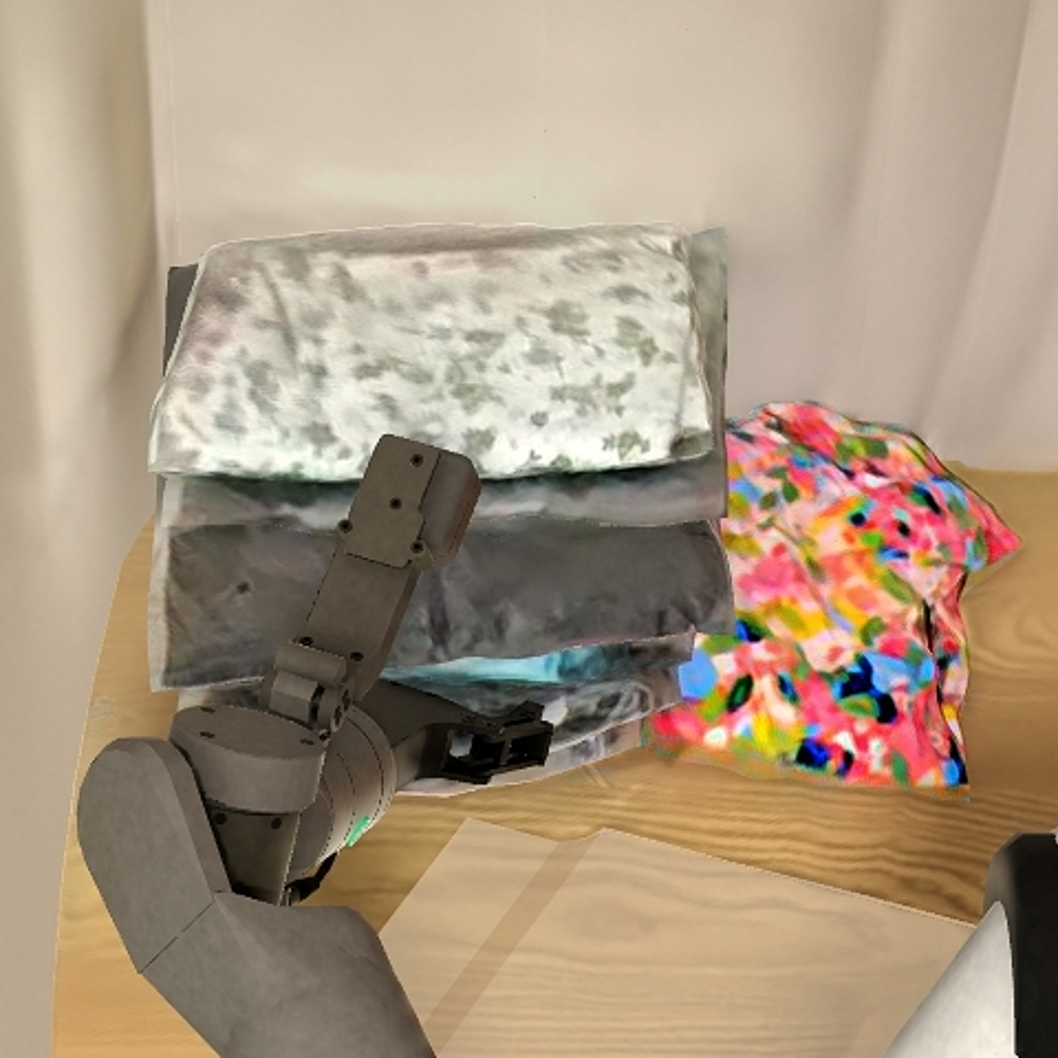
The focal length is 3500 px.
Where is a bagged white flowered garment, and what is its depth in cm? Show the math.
Location: (422, 340)
Edge pixels: (172, 356), (705, 347)
Span in the image = √((705 - 172)² + (356 - 347)²) = 533 px
True span ≈ 26.1 cm
Depth = focal length · true span / span in the image = 3500 · 26.1 / 533 = 171.4 cm
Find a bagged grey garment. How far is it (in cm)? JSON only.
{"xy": [497, 503], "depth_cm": 166.8}
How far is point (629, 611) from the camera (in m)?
1.637
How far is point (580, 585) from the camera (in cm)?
164.9
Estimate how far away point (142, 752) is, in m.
1.234
